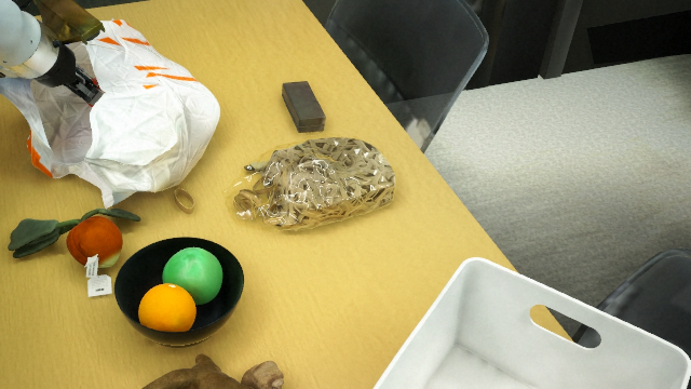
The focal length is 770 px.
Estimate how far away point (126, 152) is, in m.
1.148
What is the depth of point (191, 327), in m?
1.045
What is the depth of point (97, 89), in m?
1.261
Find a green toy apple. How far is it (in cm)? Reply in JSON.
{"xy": [191, 269], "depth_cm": 102.8}
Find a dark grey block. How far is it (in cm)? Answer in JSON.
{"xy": [298, 107], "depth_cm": 140.3}
